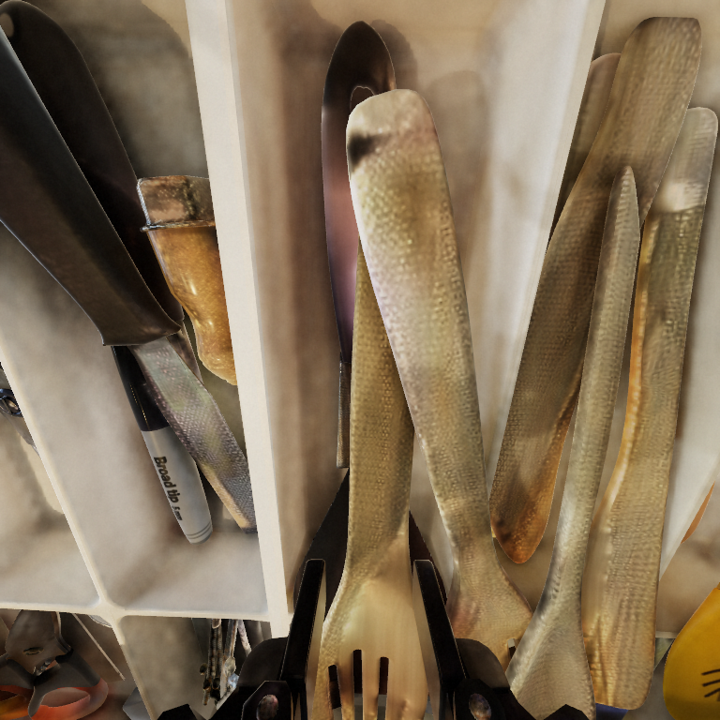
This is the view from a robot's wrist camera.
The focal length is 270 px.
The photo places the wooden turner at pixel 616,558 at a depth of 13 centimeters.
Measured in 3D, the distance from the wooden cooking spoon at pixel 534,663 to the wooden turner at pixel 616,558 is 6 centimeters.
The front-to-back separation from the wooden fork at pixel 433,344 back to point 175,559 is 8 centimeters.
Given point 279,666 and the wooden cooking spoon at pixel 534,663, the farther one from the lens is the wooden cooking spoon at pixel 534,663.
